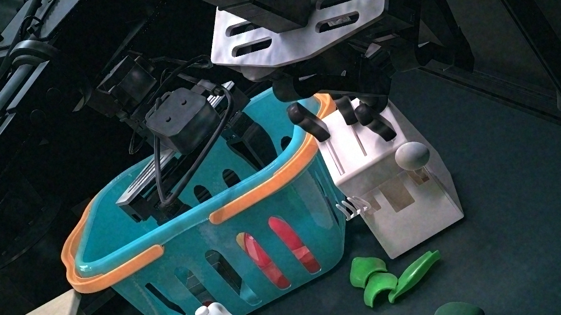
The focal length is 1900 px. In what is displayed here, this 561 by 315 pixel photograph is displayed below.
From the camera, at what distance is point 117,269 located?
1630 millimetres

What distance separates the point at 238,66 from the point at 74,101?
213mm

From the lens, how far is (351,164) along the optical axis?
1.562 meters

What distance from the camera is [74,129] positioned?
209.3 cm

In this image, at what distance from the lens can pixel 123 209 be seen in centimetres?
168.0

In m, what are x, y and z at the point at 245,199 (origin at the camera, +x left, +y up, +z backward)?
(0.030, -0.036, -1.592)

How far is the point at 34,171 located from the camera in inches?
83.05

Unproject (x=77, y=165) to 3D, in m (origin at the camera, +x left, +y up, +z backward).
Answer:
(0.226, -0.009, -2.112)

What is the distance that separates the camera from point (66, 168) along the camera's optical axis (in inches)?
83.15

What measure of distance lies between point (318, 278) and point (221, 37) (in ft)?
1.836

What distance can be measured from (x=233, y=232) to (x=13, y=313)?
366mm

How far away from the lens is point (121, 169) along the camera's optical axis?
83.46 inches

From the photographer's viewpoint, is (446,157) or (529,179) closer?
(529,179)

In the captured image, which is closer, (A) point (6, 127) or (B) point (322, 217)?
(A) point (6, 127)

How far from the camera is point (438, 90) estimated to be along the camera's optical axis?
186.2cm

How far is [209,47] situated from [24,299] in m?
0.388
